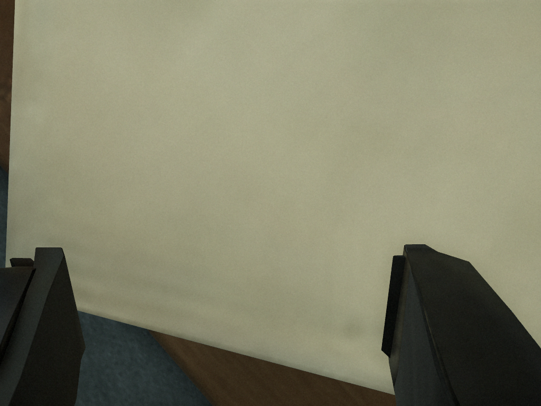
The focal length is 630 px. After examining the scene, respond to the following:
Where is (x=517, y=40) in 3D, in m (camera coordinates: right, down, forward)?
(0.052, -0.034, 0.132)

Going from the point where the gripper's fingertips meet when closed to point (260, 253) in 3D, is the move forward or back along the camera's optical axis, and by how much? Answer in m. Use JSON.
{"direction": "forward", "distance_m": 0.053}

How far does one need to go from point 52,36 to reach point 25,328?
9.8 cm

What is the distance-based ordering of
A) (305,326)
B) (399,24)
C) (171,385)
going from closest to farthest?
(399,24) → (305,326) → (171,385)

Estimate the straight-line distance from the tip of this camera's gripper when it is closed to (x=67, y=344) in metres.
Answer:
0.026

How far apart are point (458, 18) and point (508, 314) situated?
75 mm

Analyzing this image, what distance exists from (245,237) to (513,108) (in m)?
0.068

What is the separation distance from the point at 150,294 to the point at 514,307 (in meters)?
0.090

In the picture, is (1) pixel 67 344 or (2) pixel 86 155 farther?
(2) pixel 86 155

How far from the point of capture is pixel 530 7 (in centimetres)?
13.0

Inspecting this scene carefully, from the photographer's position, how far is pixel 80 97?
160mm

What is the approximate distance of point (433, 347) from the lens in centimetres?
7.8

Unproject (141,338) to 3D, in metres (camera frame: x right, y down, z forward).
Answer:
(-0.062, 0.065, 0.304)

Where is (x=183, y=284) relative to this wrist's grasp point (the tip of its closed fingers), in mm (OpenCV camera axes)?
(-16, 5, 60)

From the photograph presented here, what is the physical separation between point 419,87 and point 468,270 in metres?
0.060

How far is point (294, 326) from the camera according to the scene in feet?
0.518

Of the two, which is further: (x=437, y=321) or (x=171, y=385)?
(x=171, y=385)

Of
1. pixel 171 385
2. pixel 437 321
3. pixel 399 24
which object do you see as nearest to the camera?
pixel 437 321

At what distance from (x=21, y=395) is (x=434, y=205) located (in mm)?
97

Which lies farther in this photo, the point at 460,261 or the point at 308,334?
the point at 308,334

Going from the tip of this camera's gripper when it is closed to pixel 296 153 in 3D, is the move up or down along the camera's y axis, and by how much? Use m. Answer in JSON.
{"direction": "up", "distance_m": 0.027}

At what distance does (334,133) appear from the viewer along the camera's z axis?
0.477ft

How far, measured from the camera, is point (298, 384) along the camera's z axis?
0.274m

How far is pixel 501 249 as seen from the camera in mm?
141

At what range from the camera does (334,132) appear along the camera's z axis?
145 mm

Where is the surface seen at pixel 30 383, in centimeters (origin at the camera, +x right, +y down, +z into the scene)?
(-3.1, 2.3, 8.1)

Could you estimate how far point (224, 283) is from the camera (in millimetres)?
161
